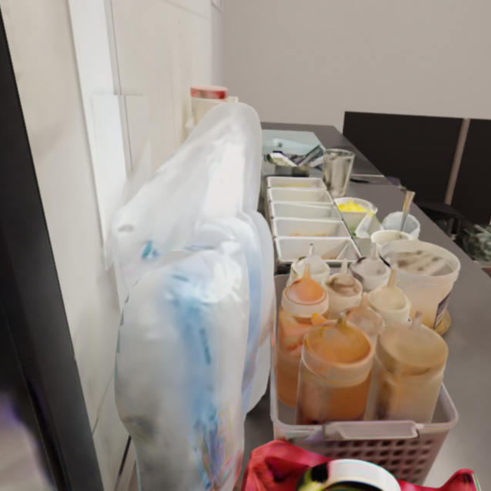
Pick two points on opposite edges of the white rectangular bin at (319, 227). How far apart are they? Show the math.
Physical size ≈ 14.0 cm
Edges: (273, 227), (346, 228)
Size in pixels = √((346 - 273)² + (228 - 227)²) = 73 px
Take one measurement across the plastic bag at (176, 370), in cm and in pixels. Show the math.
Physical size ≈ 6.8 cm
Edges: (114, 369), (217, 371)
Size in pixels = √((217 - 114)² + (371 - 369)²) = 103 px
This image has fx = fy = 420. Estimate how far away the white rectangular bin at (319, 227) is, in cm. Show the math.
Distance from the camera = focal length × physical size / size in pixels = 420 × 14.0 / 73 = 80.5 cm
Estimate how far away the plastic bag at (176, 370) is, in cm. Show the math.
Distance from the camera = focal length × physical size / size in pixels = 420 × 6.8 / 103 = 27.7 cm
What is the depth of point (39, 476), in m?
0.248
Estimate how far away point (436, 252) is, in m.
0.715
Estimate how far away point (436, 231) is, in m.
1.052
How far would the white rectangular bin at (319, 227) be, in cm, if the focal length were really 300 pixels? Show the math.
Distance from the camera = focal length × physical size / size in pixels = 300 × 14.0 / 73 = 57.5 cm
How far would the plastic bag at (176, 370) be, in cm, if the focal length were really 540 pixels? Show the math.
Distance from the camera = focal length × physical size / size in pixels = 540 × 6.8 / 103 = 35.7 cm
